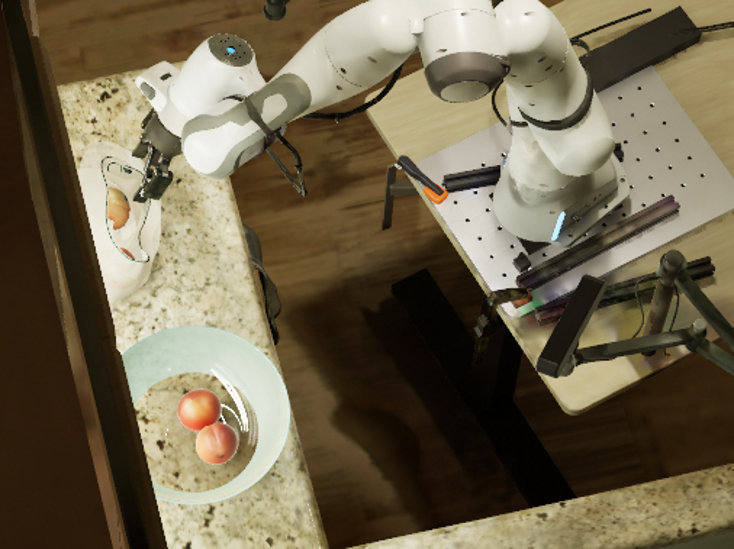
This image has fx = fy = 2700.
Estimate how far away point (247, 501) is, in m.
4.12
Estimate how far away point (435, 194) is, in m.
4.40
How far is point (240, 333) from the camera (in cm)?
424.9
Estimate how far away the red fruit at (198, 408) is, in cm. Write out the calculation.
Actual size ≈ 6.7 cm
Endpoints: (179, 418), (218, 399)
Size in the image = sqrt((218 - 179)^2 + (418 - 399)^2) = 43 px
Distance = focal length * actual size / size in the image = 2700 * 6.7 / 43 = 420.7 cm
